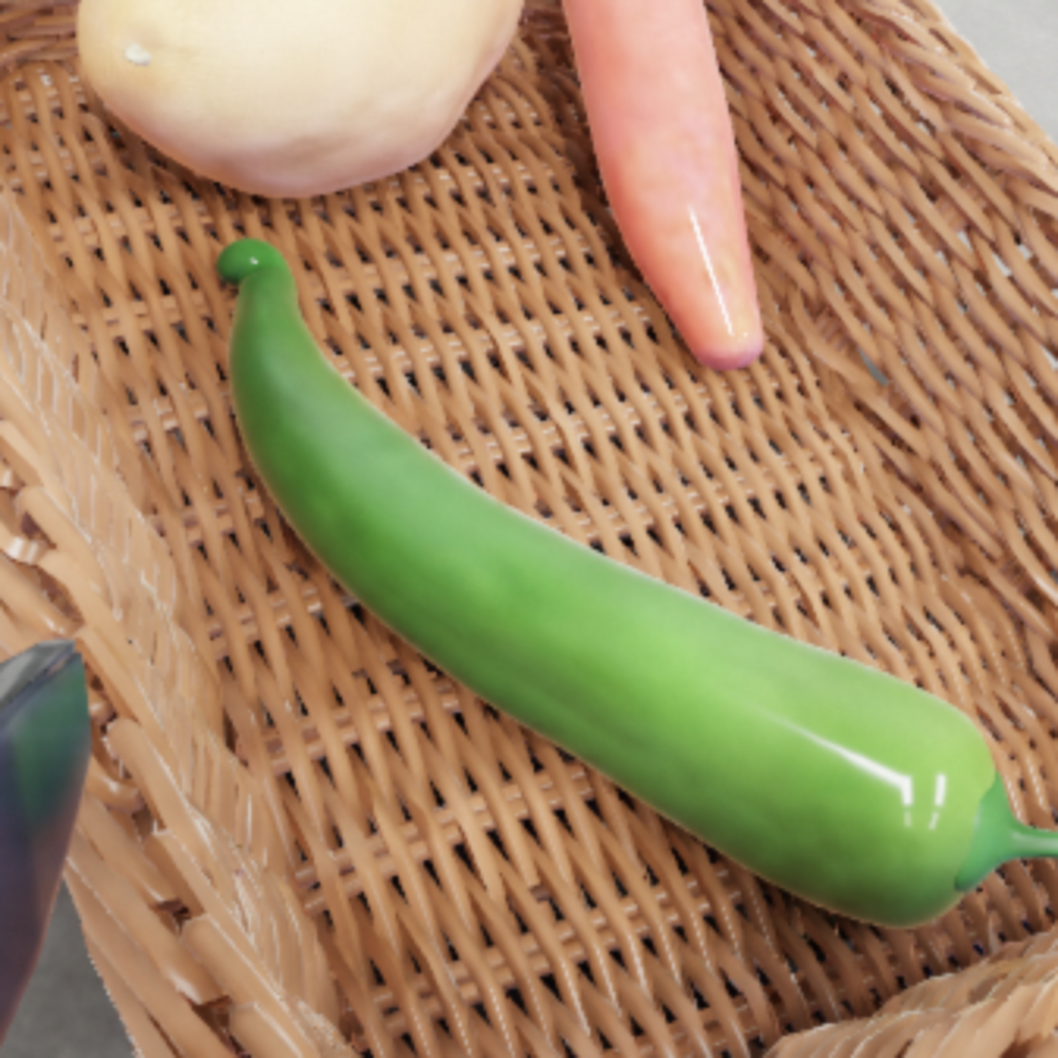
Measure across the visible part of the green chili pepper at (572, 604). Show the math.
True span ≈ 13.2 cm
Edges: (229, 373), (982, 881)
Apparent span = √((982 - 229)² + (881 - 373)²) = 908 px
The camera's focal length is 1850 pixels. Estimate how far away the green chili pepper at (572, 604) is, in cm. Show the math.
Distance = focal length × true span / apparent span = 1850 × 13.2 / 908 = 26.9 cm
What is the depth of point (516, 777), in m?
0.264
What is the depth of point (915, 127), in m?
0.341
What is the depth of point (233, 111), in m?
0.296
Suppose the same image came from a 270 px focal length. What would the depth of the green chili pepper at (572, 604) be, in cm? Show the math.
Distance = focal length × true span / apparent span = 270 × 13.2 / 908 = 3.9 cm
